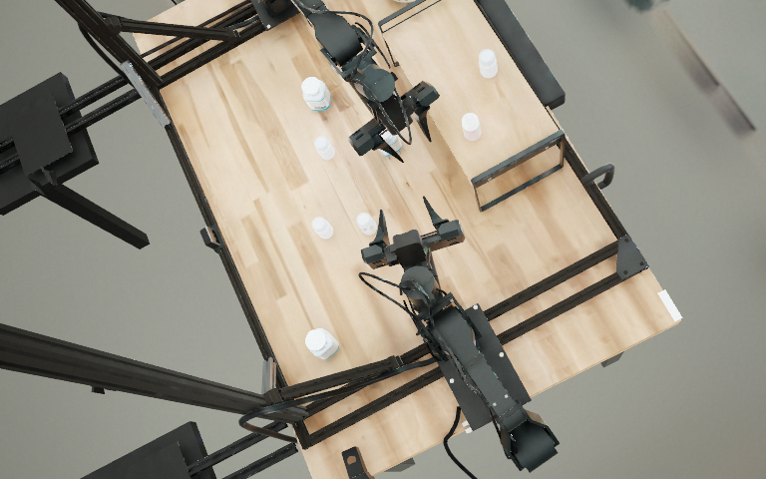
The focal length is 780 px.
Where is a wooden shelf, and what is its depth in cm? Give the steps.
Pixel: (439, 41)
Opposite edges: (431, 117), (517, 66)
Size in pixels = √((517 − 431)² + (117 − 66)²) = 100 px
True size ≈ 19.6 cm
Depth = focal length × true size ÷ size in pixels = 780 × 19.6 ÷ 100 = 152.9 cm
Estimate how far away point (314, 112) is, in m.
1.766
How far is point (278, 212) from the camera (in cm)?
171.4
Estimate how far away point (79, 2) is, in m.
1.535
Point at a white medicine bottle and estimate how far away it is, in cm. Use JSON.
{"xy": [323, 353], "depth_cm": 154.6}
